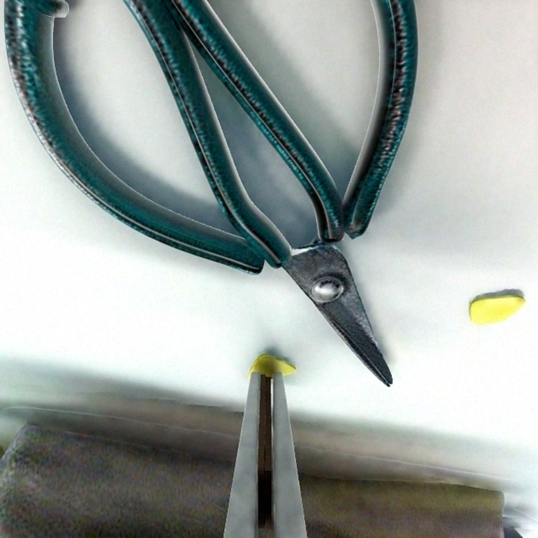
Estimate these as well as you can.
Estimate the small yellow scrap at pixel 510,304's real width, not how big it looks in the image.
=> 19 mm or so.
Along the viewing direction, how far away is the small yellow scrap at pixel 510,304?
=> Estimated at 144 mm.
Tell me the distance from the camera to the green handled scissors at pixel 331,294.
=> It's 130 mm away.
